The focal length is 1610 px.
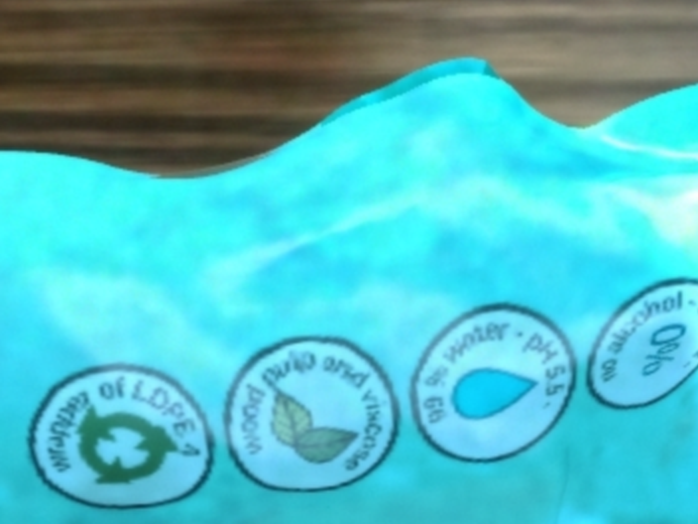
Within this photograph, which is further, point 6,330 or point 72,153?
point 72,153

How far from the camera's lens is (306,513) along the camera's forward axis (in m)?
0.129

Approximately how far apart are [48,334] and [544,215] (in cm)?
3.8

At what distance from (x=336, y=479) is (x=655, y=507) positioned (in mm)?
36

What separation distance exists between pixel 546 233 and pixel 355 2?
0.076 m

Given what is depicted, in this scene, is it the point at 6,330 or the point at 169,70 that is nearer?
the point at 6,330

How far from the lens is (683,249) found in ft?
0.409

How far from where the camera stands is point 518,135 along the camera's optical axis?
0.117 meters

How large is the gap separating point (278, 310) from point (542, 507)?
33 mm

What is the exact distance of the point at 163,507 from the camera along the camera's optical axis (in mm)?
125

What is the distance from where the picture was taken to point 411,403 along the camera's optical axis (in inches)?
4.87

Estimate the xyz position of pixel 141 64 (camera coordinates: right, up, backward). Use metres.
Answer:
(-0.025, 0.024, -0.198)

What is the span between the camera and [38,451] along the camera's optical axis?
119 millimetres

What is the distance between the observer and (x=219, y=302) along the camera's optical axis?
0.386 ft

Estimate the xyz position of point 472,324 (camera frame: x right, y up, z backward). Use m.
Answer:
(0.009, -0.005, -0.122)

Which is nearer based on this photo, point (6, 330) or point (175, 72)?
point (6, 330)

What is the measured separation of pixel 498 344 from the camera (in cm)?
12.3
